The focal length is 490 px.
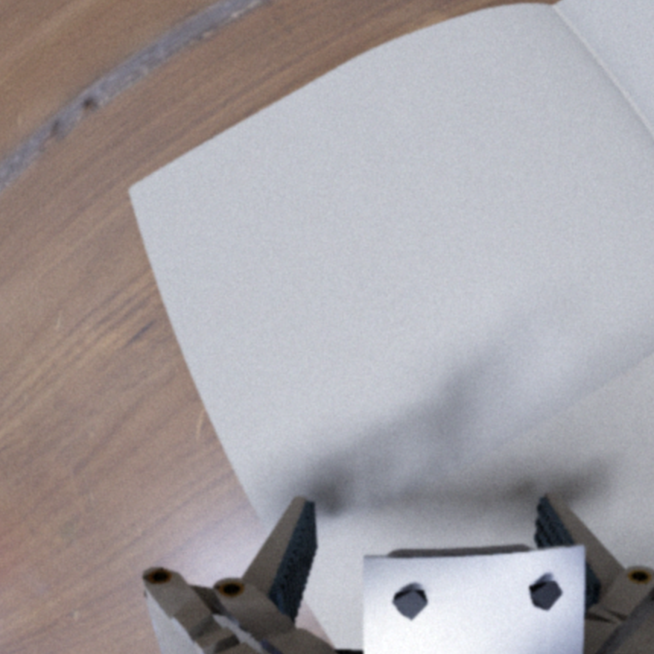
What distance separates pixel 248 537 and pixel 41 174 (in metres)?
0.210

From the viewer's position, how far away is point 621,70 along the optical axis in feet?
0.607

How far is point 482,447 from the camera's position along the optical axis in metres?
0.175

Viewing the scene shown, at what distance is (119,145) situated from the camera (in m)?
0.221

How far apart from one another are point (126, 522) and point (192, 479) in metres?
0.041

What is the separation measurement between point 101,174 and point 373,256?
0.145 m

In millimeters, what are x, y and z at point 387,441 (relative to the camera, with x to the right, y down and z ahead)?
(22, 44, 182)

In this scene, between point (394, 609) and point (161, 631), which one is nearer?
point (394, 609)

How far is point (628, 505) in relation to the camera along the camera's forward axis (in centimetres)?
16.2

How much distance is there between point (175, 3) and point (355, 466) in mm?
263

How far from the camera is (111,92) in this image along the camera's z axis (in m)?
0.228

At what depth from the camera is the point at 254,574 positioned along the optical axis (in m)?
0.116

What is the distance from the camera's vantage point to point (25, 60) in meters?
0.246

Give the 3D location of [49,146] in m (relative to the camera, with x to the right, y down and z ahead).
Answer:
(-0.158, -0.094, 0.230)

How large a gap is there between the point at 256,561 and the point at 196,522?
8.0cm

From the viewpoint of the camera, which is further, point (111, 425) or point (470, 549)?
point (111, 425)

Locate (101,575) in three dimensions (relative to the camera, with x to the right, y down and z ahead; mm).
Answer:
(-109, 117, 194)

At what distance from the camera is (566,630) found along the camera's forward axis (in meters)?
0.047

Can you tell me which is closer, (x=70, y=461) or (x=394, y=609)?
(x=394, y=609)

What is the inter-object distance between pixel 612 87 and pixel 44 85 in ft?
1.041

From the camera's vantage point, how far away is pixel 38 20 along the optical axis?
0.825 ft

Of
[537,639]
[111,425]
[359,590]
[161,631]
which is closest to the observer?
[537,639]

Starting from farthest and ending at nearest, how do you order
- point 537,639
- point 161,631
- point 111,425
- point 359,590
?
1. point 111,425
2. point 359,590
3. point 161,631
4. point 537,639
